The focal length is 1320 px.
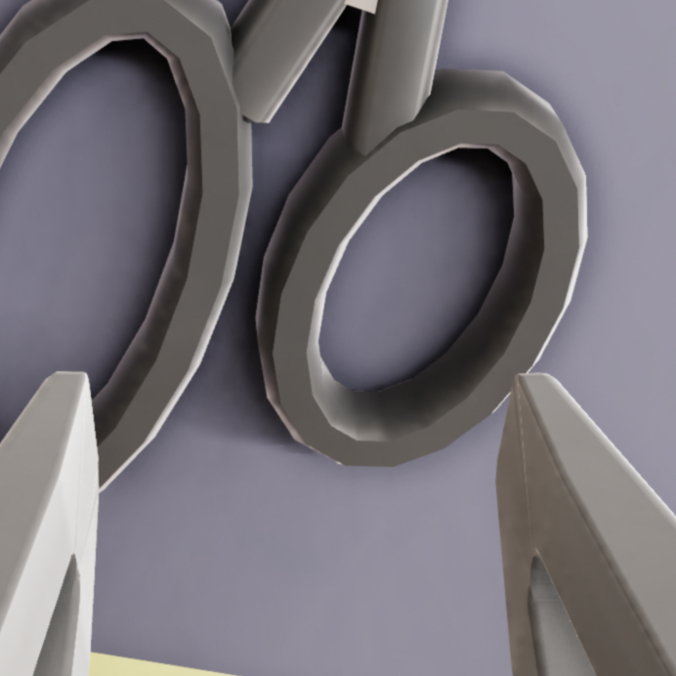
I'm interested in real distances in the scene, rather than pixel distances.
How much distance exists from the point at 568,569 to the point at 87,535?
0.131ft

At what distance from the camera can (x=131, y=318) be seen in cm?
17.3

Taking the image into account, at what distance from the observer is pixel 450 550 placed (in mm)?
199

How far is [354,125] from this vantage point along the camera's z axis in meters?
0.15

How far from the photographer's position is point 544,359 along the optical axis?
0.18m

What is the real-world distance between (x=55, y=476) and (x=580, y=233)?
0.280ft

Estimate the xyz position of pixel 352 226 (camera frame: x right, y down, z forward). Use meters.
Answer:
(0.002, -0.013, 0.155)

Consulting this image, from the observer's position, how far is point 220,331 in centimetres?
17.5

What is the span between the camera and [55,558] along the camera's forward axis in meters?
0.09

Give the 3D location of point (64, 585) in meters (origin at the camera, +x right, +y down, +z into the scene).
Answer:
(-0.022, 0.020, 0.105)

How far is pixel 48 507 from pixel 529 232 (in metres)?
0.09

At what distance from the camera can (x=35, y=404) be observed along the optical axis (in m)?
0.10

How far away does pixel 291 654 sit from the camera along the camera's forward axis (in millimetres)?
208

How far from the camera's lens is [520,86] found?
155 mm

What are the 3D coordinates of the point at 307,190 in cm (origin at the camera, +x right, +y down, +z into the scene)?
(-0.4, -1.8, 15.6)
